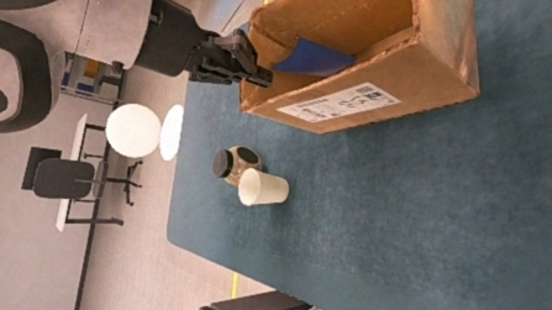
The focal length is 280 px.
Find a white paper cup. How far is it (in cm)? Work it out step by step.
Position in the image: (266, 185)
Endpoints: (239, 183), (285, 198)
Size in pixels = √((285 − 239)² + (198 − 183)²) = 48 px
True size ≈ 10.0 cm
Distance = focal length × true size ÷ size in pixels = 280 × 10.0 ÷ 48 = 58.3 cm
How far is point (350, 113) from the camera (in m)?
0.362
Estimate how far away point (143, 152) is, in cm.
209.5
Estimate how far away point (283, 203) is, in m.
0.601
